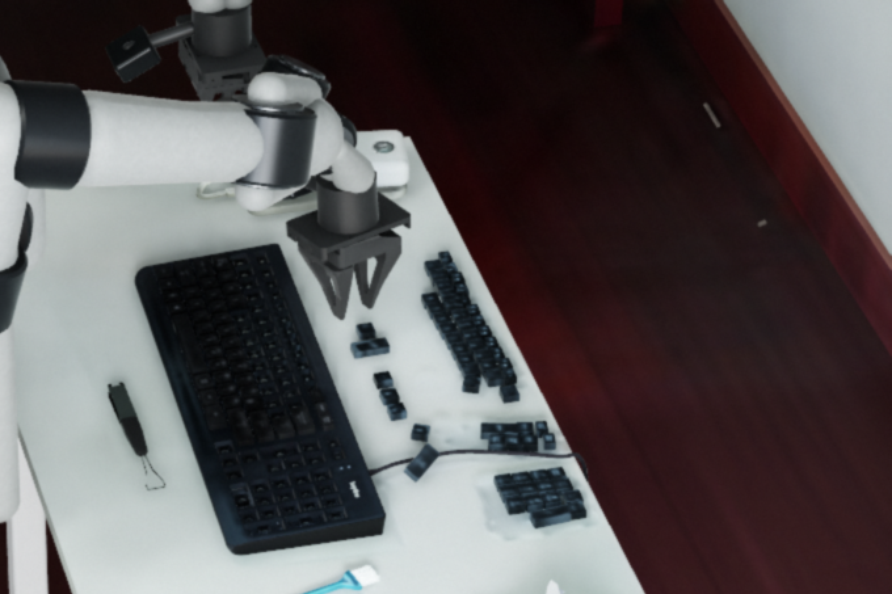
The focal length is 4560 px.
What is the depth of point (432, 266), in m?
4.398
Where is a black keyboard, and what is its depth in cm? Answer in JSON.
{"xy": [304, 476], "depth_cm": 413.9}
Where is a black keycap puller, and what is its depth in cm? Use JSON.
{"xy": [127, 420], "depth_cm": 421.1}
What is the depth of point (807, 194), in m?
5.699
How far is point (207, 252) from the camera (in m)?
4.432
